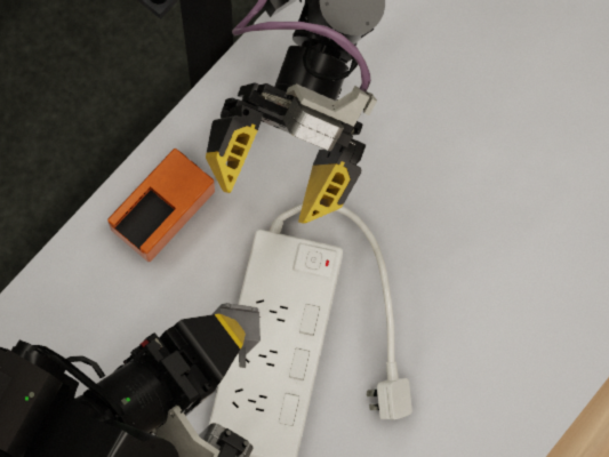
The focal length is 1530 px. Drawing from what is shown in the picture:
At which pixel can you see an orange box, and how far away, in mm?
(175, 201), 1467 mm

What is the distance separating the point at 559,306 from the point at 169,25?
93.7 centimetres

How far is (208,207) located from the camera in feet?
4.93

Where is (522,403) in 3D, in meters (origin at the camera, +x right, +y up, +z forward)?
(0.208, -0.168, 1.459)

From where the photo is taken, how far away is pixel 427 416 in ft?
4.77

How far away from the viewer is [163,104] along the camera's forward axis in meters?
2.19

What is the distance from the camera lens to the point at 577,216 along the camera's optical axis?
4.957 feet

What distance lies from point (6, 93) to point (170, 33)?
251 millimetres

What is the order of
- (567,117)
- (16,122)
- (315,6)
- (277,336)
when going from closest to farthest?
(315,6) → (277,336) → (567,117) → (16,122)

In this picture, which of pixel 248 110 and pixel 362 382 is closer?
pixel 248 110

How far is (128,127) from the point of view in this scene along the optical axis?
217.8cm

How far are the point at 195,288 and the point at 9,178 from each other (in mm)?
750

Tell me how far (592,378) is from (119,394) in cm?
49.4

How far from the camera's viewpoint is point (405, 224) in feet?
4.93

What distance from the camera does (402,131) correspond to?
5.021ft

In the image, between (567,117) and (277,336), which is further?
(567,117)

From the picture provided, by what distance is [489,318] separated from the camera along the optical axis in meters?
1.48

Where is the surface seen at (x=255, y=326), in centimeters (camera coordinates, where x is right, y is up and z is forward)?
(-4.2, -8.3, 130.4)
